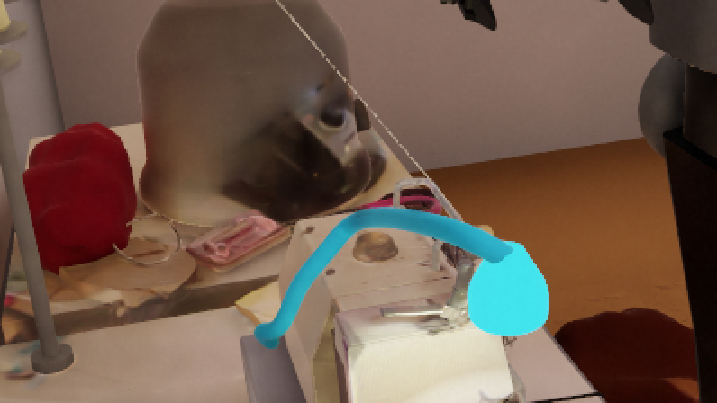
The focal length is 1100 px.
Relative to the camera, the spot at 222,38 sits at a depth of 1.26 metres.
Measured point to point, the spot at 145,279 and the large rounded dome at 202,105 are 0.23 metres apart.
The vector from the spot at 476,317 to the spot at 202,45 has a length of 0.82 metres.
In camera coordinates, the large rounded dome at 202,105 has a depth of 1.27 metres.
